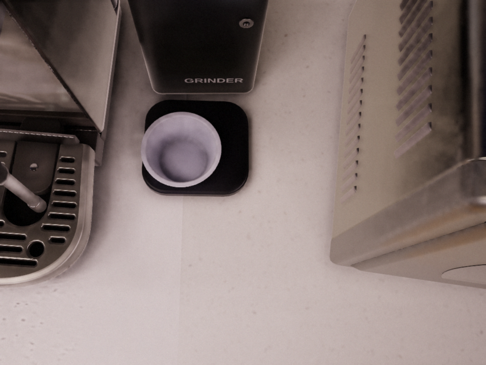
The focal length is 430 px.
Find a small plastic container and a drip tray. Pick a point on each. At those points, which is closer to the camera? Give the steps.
Small plastic container: pixel (175, 141), depth ≈ 45.5 cm
Drip tray: pixel (46, 274), depth ≈ 38.3 cm
Compare the depths: 38.3 < 45.5
Closer to the camera: drip tray
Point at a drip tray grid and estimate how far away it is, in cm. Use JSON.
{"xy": [30, 231], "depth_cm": 39.1}
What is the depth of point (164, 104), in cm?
46.8
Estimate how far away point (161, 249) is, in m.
0.439
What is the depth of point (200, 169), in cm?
44.8
